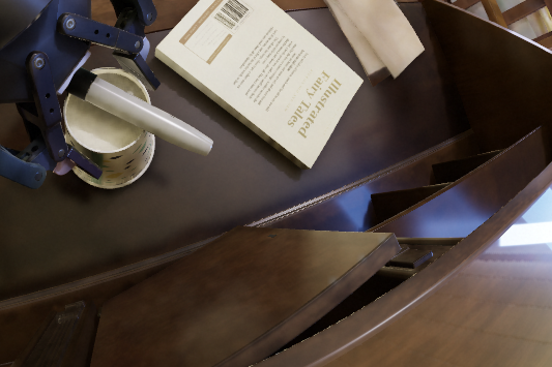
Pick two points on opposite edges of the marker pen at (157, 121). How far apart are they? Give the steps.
True size ≈ 8.5 cm
Edges: (89, 87), (211, 148)
Size in pixels = √((211 - 89)² + (148 - 87)²) = 136 px
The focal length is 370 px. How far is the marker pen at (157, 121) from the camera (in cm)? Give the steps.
Depth = focal length × true size / size in pixels = 370 × 8.5 / 136 = 23.1 cm
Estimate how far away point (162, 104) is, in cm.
35.7
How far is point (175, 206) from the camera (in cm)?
34.2
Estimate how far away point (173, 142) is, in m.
0.227
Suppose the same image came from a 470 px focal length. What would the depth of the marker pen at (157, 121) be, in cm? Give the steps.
Depth = focal length × true size / size in pixels = 470 × 8.5 / 136 = 29.4 cm
